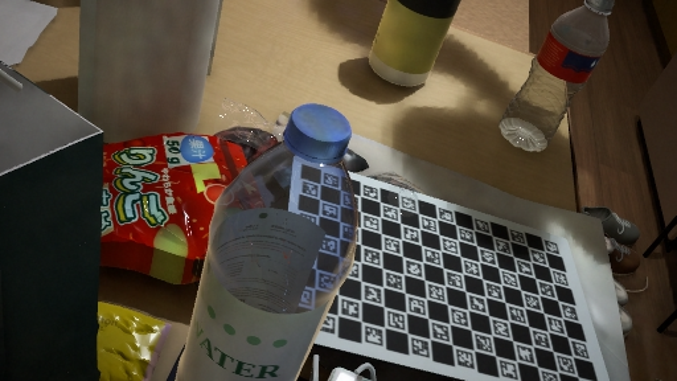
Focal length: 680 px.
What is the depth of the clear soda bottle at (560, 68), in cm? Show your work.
Actual span ~ 18.3 cm
Edge pixels: (516, 146), (595, 9)
Span in pixels = sqrt((595 - 516)**2 + (146 - 9)**2) = 158 px
Depth = focal length * actual span / span in pixels = 680 * 18.3 / 158 = 78.8 cm
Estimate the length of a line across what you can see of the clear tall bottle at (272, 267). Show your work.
Actual span ~ 7.5 cm
Edge pixels: (206, 253), (342, 283)
Span in pixels = sqrt((342 - 206)**2 + (283 - 253)**2) = 139 px
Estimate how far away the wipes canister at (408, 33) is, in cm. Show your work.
Actual span ~ 8.1 cm
Edge pixels: (381, 22), (440, 47)
Span in pixels = sqrt((440 - 381)**2 + (47 - 22)**2) = 64 px
Depth = focal length * actual span / span in pixels = 680 * 8.1 / 64 = 86.1 cm
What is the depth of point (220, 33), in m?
0.852
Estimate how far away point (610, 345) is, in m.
0.638
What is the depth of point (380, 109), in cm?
82.6
